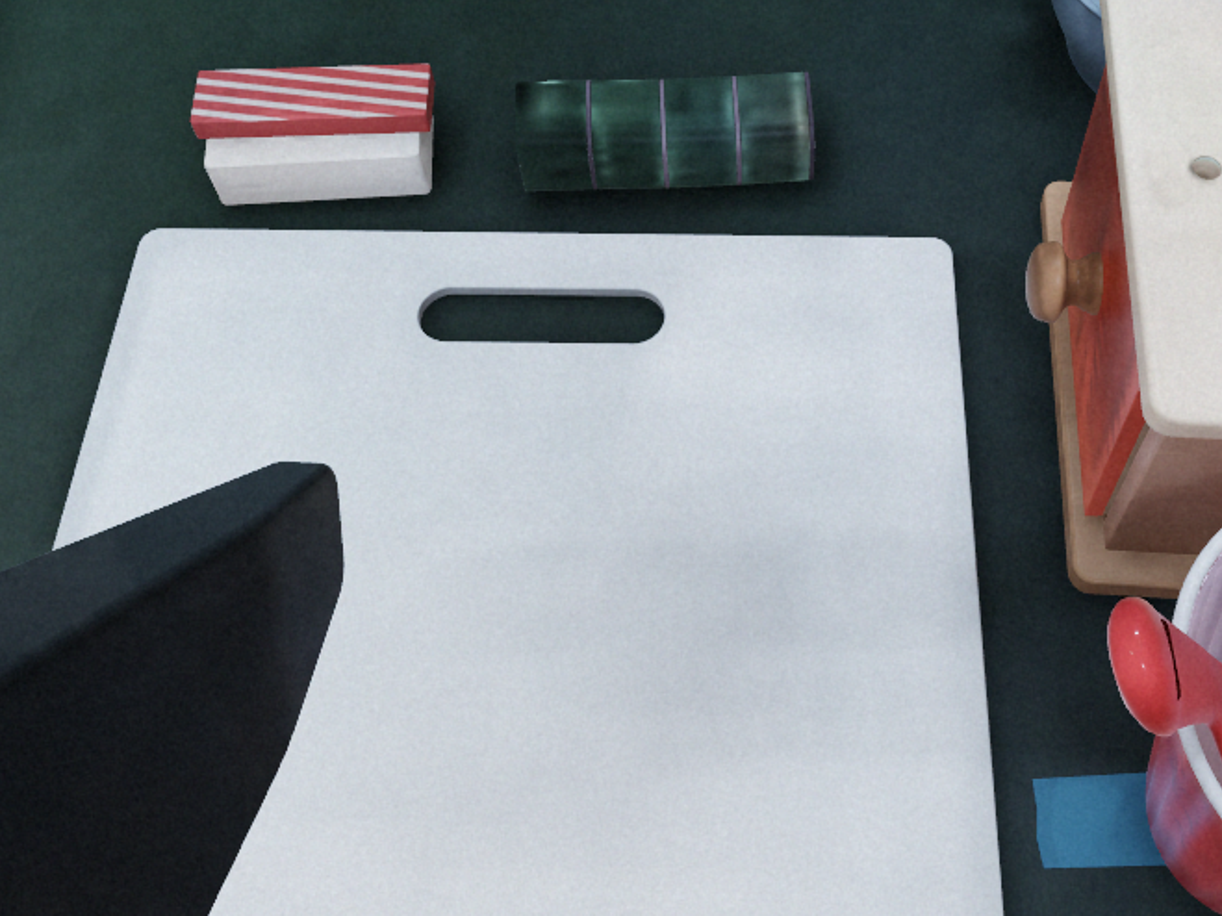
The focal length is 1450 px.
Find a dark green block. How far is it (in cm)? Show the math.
Pixel: (729, 115)
Edges: (515, 137), (813, 127)
Size in the image = √((813 - 515)² + (137 - 127)²) = 298 px
True size ≈ 10.1 cm
Depth = focal length · true size / size in the image = 1450 · 10.1 / 298 = 49.1 cm
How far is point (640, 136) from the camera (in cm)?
49.1
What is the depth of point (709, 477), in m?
0.453
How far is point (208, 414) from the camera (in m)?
0.463
